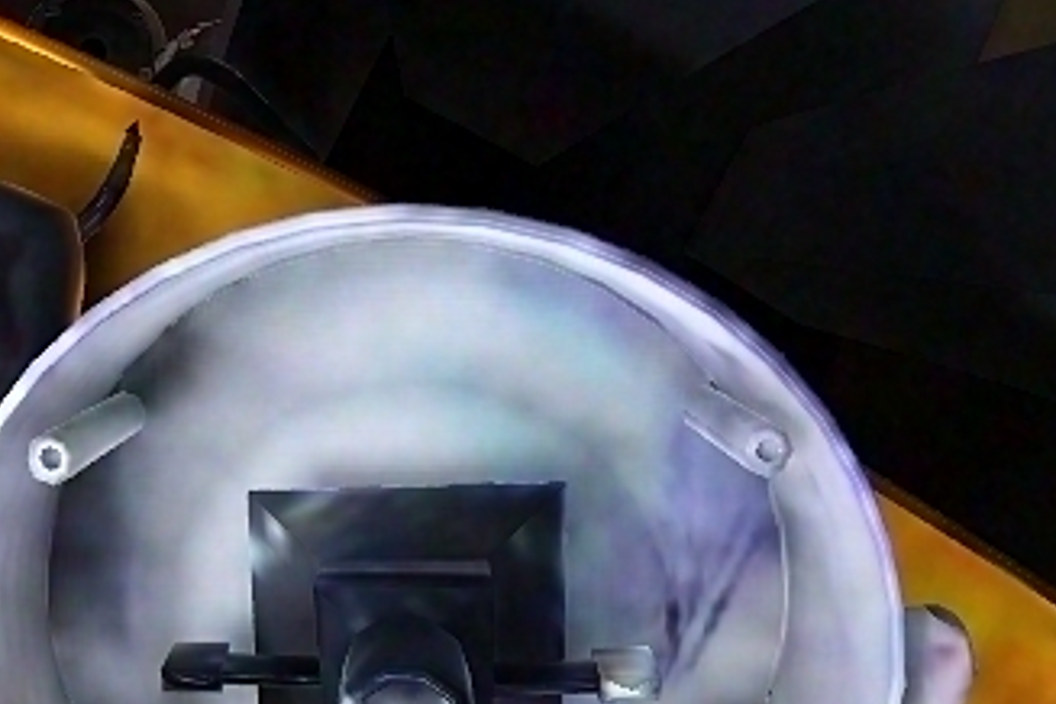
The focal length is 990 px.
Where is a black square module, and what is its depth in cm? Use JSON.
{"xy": [460, 637], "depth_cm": 11.8}
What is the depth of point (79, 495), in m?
0.14
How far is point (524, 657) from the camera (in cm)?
13.0
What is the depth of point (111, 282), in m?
0.16
